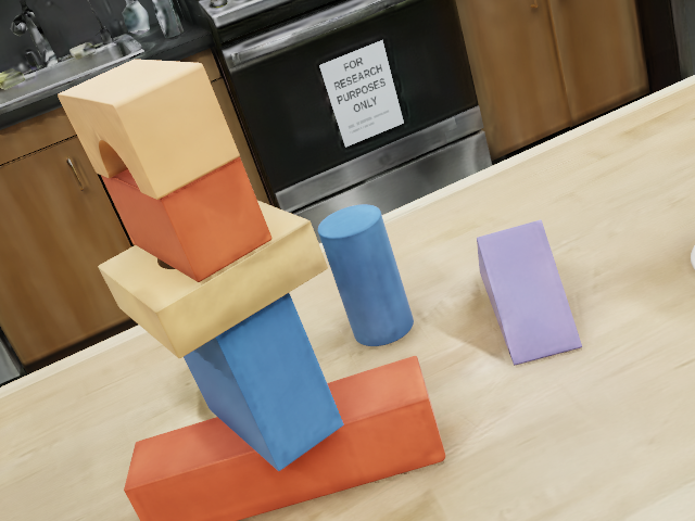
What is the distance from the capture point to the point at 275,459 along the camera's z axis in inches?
14.39

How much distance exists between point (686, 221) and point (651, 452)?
0.204m

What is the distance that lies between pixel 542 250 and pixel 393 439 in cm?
14.2

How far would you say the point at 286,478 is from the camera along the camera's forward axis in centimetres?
39.6

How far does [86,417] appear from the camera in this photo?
531 mm

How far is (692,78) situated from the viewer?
715mm

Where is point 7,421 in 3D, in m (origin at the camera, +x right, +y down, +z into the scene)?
(-0.227, 0.108, 0.556)

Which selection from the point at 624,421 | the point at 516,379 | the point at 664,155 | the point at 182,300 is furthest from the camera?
the point at 664,155

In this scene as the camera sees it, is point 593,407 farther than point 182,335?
Yes

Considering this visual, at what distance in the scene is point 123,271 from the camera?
362mm

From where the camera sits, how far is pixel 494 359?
457 millimetres

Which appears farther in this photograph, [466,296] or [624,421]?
[466,296]

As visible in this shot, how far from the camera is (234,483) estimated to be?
39.6 centimetres

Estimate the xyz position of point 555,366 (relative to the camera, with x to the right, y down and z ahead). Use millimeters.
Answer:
(109, 56, 437)

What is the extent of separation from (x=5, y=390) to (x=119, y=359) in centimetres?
8.8

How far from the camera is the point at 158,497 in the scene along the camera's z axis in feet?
1.300

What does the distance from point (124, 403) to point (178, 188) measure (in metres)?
0.263
